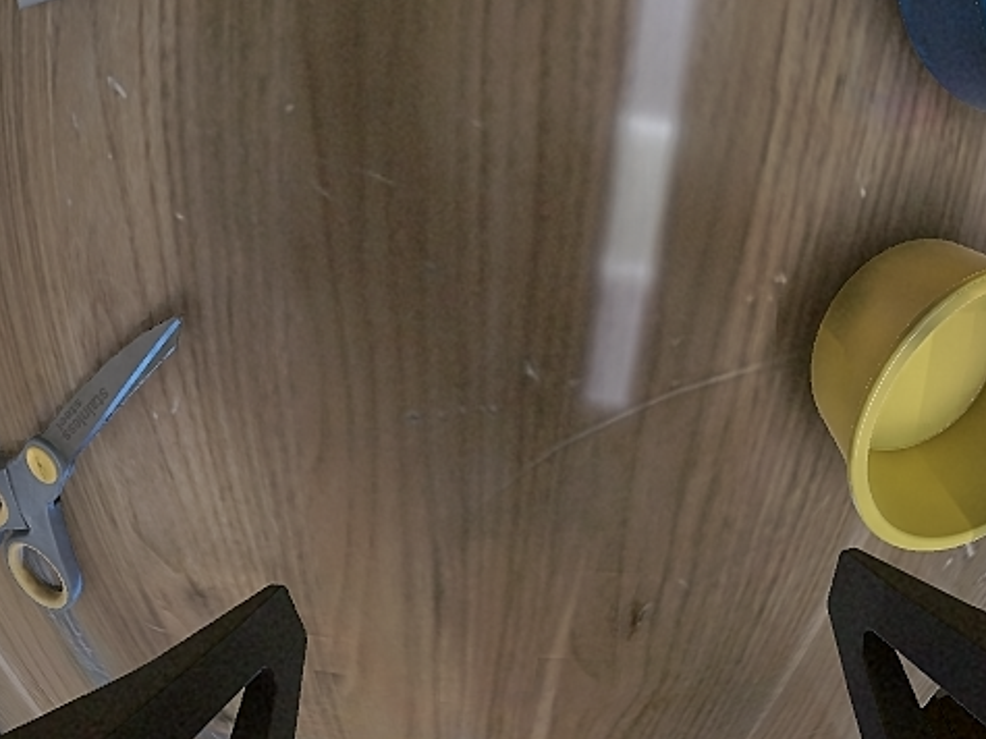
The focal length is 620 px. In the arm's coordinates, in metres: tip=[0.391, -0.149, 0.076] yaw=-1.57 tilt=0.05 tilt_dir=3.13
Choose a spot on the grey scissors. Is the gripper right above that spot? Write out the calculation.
Grey scissors: at (17, 474)
Spot straight below the gripper: (552, 375)
Gap right in the image ≈ -0.205 m
Gap up in the image ≈ -0.018 m
Image right, in the arm's axes = (cos(yaw), sin(yaw)) = (cos(-1.57), sin(-1.57)) = (0.001, -1.000)
Image up, in the arm's axes = (-sin(yaw), cos(yaw)) = (1.000, 0.001)
Move = gap right × image right + gap up × image up = -0.205 × (0.001, -1.000) + (-0.018) × (1.000, 0.001) = (-0.018, 0.205) m
Target = tip + move = (0.391, -0.149) + (-0.018, 0.205) = (0.373, 0.056) m
Distance to move = √((-0.018)² + 0.205²) = 0.206 m
Lined up (within 0.02 m)? 0.206 ≥ 0.02, so no
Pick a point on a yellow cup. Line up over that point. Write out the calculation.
Yellow cup: at (962, 412)
Spot straight below the gripper: (552, 375)
Gap right in the image ≈ 0.135 m
Gap up in the image ≈ -0.020 m
Image right, in the arm's axes = (cos(yaw), sin(yaw)) = (cos(-1.57), sin(-1.57)) = (0.001, -1.000)
Image up, in the arm's axes = (-sin(yaw), cos(yaw)) = (1.000, 0.001)
Move = gap right × image right + gap up × image up = 0.135 × (0.001, -1.000) + (-0.020) × (1.000, 0.001) = (-0.020, -0.135) m
Target = tip + move = (0.391, -0.149) + (-0.020, -0.135) = (0.371, -0.284) m
Distance to move = √((-0.020)² + (-0.135)²) = 0.136 m
Lined up before the move (within 0.02 m)? 0.136 ≥ 0.02, so no
